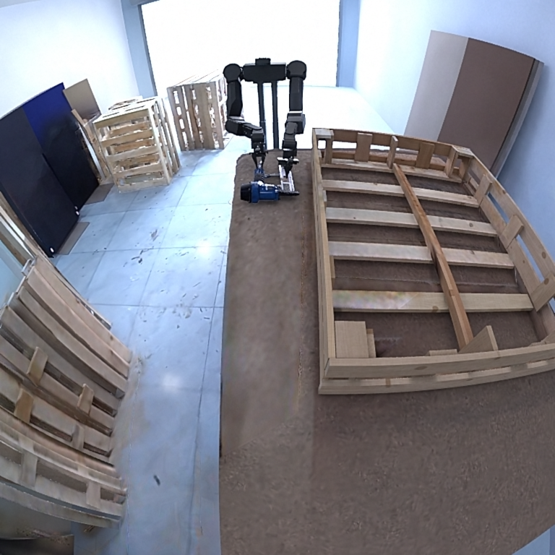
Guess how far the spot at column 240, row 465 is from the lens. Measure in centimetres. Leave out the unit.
61.6
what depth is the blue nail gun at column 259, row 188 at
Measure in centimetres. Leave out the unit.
123.3
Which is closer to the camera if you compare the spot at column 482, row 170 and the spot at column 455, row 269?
spot at column 455, row 269
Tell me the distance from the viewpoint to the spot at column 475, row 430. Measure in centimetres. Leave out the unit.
61.5
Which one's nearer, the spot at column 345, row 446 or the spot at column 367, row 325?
spot at column 345, row 446
